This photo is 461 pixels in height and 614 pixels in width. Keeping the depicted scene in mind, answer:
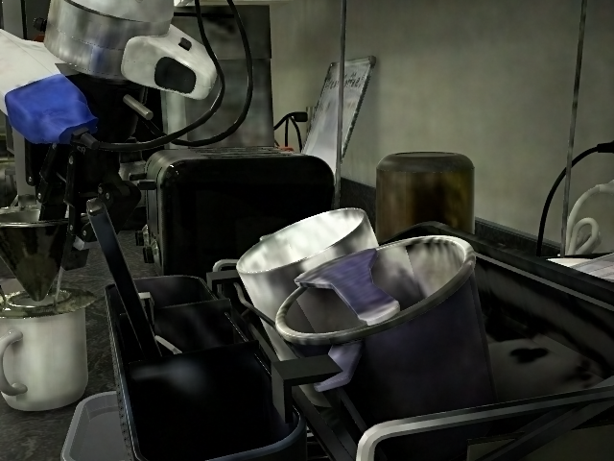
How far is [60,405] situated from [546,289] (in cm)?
47.7

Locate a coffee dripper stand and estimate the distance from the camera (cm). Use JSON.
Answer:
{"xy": [82, 296], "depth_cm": 72.6}

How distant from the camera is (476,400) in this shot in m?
0.337

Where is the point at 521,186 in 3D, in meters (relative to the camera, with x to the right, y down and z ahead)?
(0.268, -0.054, 0.978)

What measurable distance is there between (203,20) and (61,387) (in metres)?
1.065

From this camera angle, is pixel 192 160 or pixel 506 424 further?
pixel 192 160

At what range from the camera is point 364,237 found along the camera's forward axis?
0.412 metres

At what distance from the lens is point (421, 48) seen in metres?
1.245

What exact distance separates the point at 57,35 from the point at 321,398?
0.327m

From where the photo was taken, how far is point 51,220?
656 millimetres

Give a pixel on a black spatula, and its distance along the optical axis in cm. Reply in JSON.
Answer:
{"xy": [128, 283], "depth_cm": 31.1}

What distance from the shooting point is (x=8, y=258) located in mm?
680

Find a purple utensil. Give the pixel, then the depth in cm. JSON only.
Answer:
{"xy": [340, 276], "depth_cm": 36.7}

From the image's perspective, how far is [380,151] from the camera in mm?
1453

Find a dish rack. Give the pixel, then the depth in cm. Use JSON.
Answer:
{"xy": [512, 410], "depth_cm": 25.8}

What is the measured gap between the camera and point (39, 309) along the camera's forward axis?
68.2 cm

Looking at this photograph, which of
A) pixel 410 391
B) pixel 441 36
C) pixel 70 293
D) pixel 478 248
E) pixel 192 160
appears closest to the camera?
pixel 410 391

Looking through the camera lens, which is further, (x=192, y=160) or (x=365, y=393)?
(x=192, y=160)

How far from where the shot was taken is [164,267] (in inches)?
42.28

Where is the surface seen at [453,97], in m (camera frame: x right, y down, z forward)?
(0.214, -0.194, 1.146)

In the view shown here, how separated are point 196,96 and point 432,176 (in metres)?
0.272
